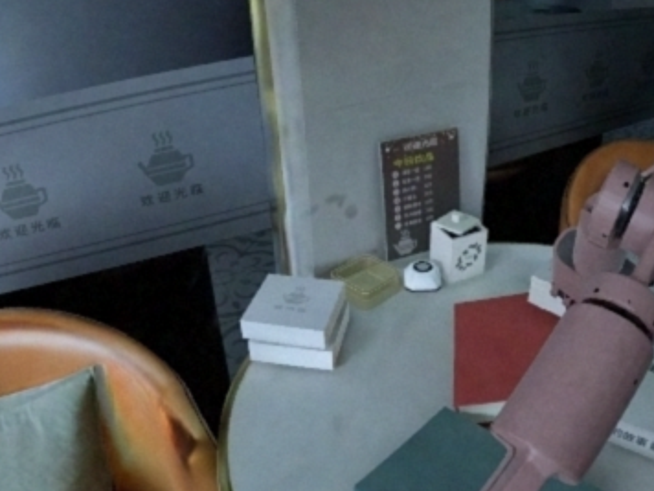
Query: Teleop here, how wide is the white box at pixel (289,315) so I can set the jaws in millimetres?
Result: 125 mm.
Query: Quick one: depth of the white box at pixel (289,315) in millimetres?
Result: 770 mm.
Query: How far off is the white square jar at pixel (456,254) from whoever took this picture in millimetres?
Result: 877 mm.
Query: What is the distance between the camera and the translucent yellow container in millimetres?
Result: 908 mm.
